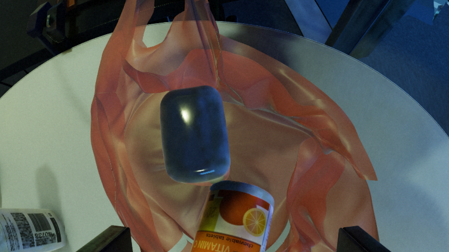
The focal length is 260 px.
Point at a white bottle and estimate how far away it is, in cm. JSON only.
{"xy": [31, 230], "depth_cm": 17.0}
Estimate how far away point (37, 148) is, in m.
0.244
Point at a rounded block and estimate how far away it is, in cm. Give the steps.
Location: (184, 146)
Endpoints: (188, 87), (200, 185)
Size in the image = sqrt((200 - 188)^2 + (185 - 87)^2) = 99 px
Physical size: about 6.3 cm
Distance = focal length * physical size / size in the image = 260 * 6.3 / 99 = 16.5 cm
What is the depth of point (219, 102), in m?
0.163
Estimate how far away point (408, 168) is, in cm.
25.2
